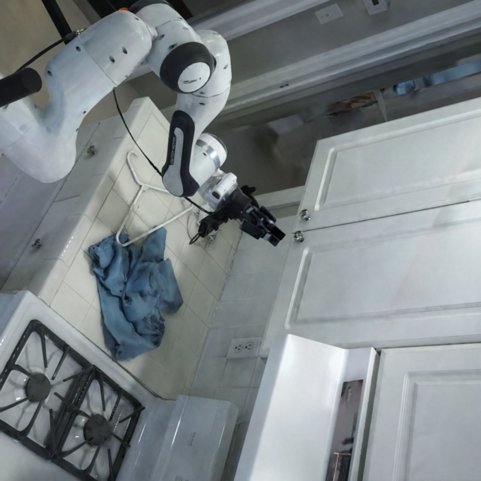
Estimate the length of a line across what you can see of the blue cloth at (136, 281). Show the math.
True span ≈ 30.9 cm
Edges: (129, 243), (149, 350)
Span in the image = √((149 - 129)² + (350 - 243)²) = 109 px
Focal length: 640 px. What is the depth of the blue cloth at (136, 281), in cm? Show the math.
Depth = focal length × true span / span in the image = 640 × 30.9 / 109 = 181.4 cm
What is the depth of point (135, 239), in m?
1.842
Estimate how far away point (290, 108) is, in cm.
304.8
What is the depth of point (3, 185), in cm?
219.9
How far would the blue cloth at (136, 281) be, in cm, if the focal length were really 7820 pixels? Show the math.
Depth = focal length × true span / span in the image = 7820 × 30.9 / 109 = 2216.9 cm
